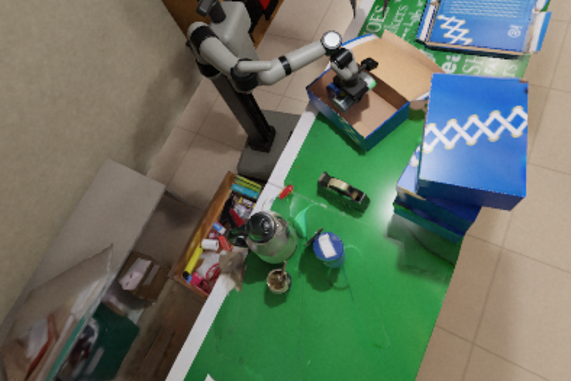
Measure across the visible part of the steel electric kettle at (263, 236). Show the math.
Actual span ≈ 14.1 cm
Opposite edges: (255, 253), (275, 213)
Apparent span = √((275 − 255)² + (253 − 213)²) = 45 px
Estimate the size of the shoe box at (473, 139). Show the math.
Actual span ≈ 33.7 cm
Opposite edges: (470, 203), (477, 75)
Apparent span = √((477 − 470)² + (203 − 75)²) = 128 px
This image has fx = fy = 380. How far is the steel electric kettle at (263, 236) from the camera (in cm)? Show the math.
Distance = focal length × actual span ÷ apparent span = 380 × 14.1 ÷ 45 = 119.1 cm
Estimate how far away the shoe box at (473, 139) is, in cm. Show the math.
Distance = focal length × actual span ÷ apparent span = 380 × 33.7 ÷ 128 = 100.0 cm
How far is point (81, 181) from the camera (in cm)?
239.6
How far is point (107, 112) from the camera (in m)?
2.402
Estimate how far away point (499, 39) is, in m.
1.395
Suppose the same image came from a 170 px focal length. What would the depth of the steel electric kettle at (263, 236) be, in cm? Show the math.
Distance = focal length × actual span ÷ apparent span = 170 × 14.1 ÷ 45 = 53.3 cm
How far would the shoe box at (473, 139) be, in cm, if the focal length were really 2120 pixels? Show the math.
Distance = focal length × actual span ÷ apparent span = 2120 × 33.7 ÷ 128 = 558.2 cm
